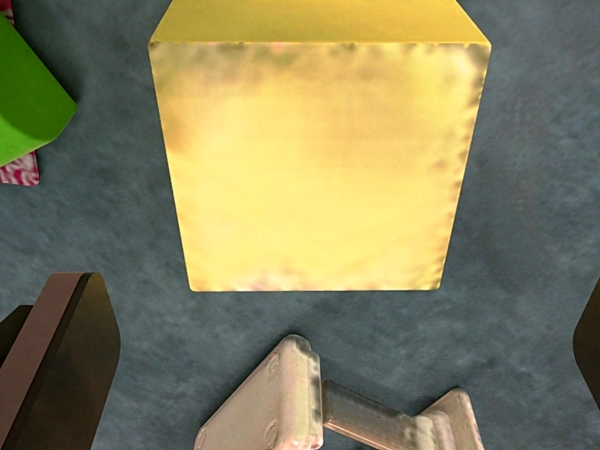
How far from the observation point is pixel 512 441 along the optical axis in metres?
0.338

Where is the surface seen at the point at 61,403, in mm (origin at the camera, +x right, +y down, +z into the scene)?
(-34, 25, 76)

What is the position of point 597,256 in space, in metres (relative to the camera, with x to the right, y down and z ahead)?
(0.133, 0.014, 0.242)

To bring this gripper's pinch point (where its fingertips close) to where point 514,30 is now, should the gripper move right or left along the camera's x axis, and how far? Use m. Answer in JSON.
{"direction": "right", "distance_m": 0.062}

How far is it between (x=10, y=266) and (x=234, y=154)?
6.68 inches

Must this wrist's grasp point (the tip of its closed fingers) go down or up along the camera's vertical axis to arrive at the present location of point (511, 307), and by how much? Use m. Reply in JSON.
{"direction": "down", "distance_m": 0.029}

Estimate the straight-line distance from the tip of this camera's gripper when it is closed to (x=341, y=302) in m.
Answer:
0.161

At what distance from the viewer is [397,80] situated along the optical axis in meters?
0.113

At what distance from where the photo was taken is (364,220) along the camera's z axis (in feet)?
0.445

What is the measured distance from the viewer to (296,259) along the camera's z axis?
143 mm

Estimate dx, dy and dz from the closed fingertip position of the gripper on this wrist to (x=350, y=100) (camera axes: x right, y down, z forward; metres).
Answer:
(0.002, -0.038, 0.014)

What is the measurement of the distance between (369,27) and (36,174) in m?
0.152

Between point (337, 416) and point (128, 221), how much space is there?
0.412 ft

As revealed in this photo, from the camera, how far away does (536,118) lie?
20.0 cm

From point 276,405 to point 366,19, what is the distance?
0.180 meters

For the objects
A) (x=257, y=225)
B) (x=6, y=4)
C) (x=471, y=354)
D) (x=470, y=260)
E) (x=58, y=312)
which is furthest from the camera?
(x=471, y=354)

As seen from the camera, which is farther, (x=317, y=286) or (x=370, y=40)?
(x=317, y=286)

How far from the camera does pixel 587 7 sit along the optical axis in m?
0.175

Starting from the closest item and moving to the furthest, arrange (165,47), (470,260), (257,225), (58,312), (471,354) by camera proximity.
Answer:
1. (58,312)
2. (165,47)
3. (257,225)
4. (470,260)
5. (471,354)

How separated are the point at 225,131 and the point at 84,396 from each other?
0.062 metres

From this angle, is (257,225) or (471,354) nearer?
(257,225)

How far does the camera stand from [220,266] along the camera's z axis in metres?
0.145

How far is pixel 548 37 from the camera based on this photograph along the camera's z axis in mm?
181

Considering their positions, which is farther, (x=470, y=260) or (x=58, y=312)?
(x=470, y=260)

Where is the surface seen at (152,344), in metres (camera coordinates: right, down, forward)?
(-0.076, 0.062, 0.277)

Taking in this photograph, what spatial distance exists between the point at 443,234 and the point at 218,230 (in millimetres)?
57

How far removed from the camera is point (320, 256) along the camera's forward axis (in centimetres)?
14.3
